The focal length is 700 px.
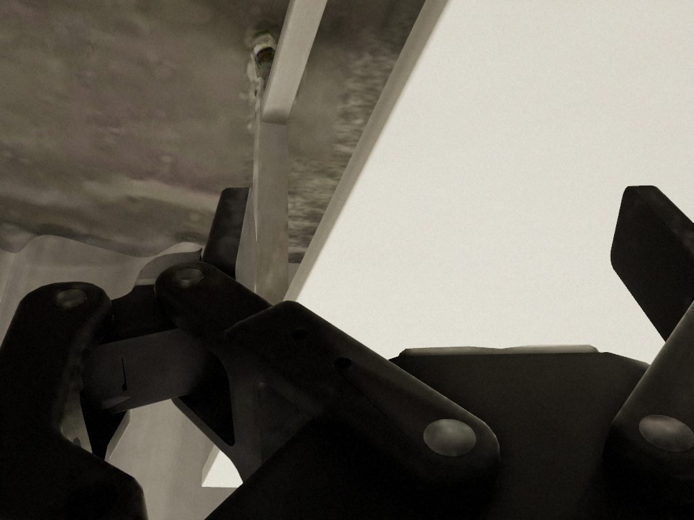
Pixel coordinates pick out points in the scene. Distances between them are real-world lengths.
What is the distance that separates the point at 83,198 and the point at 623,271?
1696mm

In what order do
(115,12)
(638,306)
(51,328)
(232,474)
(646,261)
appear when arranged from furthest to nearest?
(115,12)
(232,474)
(638,306)
(646,261)
(51,328)

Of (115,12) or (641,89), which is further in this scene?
(115,12)

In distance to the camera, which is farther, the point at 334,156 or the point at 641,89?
the point at 334,156

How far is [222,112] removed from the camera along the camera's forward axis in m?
1.467

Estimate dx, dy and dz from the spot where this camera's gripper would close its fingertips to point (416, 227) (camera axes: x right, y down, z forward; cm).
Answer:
(1.8, -0.3, 21.9)

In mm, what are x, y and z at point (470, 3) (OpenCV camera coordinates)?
(47, -97, 264)

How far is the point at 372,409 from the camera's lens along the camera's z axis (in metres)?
0.085

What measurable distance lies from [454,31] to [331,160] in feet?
4.453

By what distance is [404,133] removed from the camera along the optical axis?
0.327 meters

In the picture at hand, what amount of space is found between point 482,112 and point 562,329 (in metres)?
0.265

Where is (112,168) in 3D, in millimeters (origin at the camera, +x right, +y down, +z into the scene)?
(-540, -209, 1609)

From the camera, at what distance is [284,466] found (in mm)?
86

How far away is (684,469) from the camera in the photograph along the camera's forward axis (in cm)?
7.7

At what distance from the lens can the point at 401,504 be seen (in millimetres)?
80

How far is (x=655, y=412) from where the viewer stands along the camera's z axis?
3.34 inches

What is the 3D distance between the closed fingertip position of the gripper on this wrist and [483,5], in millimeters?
124

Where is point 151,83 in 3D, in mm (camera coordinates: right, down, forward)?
(-387, -349, 1386)

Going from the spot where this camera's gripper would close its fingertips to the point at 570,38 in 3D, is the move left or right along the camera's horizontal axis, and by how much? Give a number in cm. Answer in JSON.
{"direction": "right", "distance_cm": 6.9}

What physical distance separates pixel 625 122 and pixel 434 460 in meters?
0.291

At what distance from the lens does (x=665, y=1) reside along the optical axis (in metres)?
0.268

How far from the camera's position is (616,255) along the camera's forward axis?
168mm

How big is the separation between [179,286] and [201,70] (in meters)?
1.324

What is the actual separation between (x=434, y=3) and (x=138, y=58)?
1.170 meters

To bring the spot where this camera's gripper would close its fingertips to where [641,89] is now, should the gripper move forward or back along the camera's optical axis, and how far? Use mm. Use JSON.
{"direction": "forward", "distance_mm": 132}

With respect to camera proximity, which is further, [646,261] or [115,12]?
[115,12]

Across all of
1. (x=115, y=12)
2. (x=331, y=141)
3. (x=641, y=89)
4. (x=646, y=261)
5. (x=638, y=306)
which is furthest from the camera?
(x=331, y=141)
